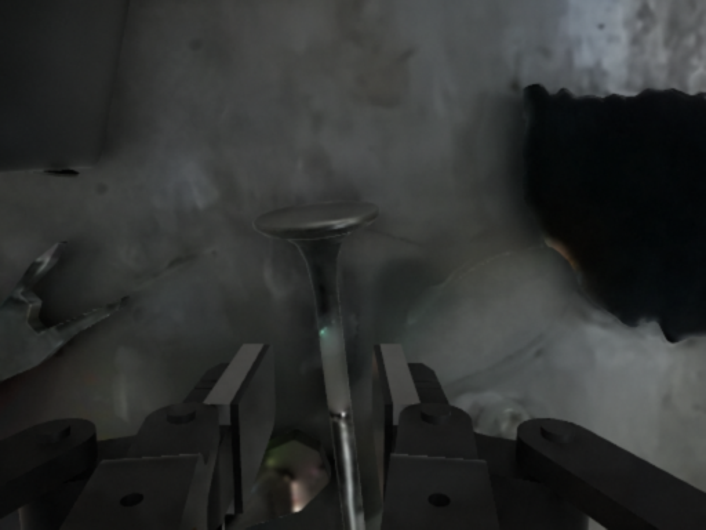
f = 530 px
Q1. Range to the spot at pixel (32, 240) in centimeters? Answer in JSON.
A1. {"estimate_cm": 19}

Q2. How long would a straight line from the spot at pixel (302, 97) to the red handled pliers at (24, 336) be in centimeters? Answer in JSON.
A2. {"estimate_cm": 13}

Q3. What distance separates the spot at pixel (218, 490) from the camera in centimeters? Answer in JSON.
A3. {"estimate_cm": 9}

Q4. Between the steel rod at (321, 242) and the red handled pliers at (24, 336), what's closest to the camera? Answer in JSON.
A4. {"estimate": "steel rod"}

